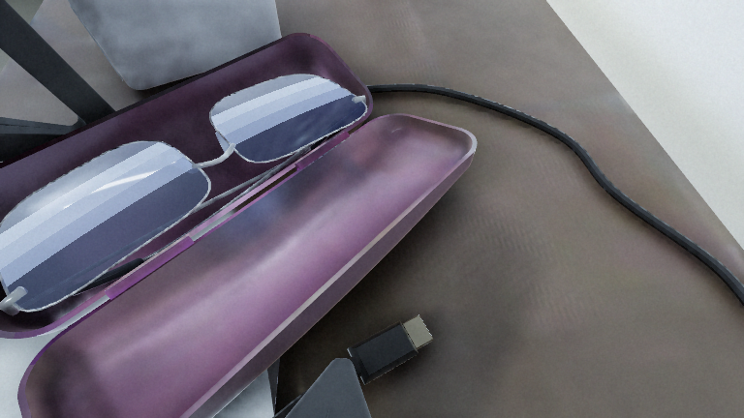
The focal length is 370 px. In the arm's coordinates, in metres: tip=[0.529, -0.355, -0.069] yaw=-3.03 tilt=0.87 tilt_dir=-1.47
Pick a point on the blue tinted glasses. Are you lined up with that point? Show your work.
Blue tinted glasses: at (46, 250)
Where the gripper would land if lowered vertically: (347, 391)
Error right in the picture ~ -0.085 m
Error up in the picture ~ 0.033 m
Picture right, in the arm's axes = (cos(yaw), sin(yaw)) = (cos(-3.03), sin(-3.03)) = (-0.994, -0.111)
Picture up, in the arm's axes = (-sin(yaw), cos(yaw)) = (0.111, -0.994)
Move = error right * picture right + error up * picture up = -0.085 * (-0.994, -0.111) + 0.033 * (0.111, -0.994) = (0.088, -0.023) m
Target = tip + move = (0.529, -0.355) + (0.088, -0.023) = (0.617, -0.378) m
Distance to move = sqrt(0.088**2 + (-0.023)**2) = 0.091 m
Lined up (within 0.02 m)? 0.091 >= 0.02, so no
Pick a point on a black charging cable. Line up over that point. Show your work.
Black charging cable: at (717, 269)
Where the gripper would land if lowered vertically: (347, 391)
Error right in the picture ~ 0.131 m
Error up in the picture ~ 0.039 m
Picture right, in the arm's axes = (cos(yaw), sin(yaw)) = (cos(-3.03), sin(-3.03)) = (-0.994, -0.111)
Picture up, in the arm's axes = (-sin(yaw), cos(yaw)) = (0.111, -0.994)
Move = error right * picture right + error up * picture up = 0.131 * (-0.994, -0.111) + 0.039 * (0.111, -0.994) = (-0.126, -0.053) m
Target = tip + move = (0.529, -0.355) + (-0.126, -0.053) = (0.403, -0.408) m
Distance to move = sqrt((-0.126)**2 + (-0.053)**2) = 0.137 m
Lined up before the move (within 0.02 m)? 0.137 >= 0.02, so no
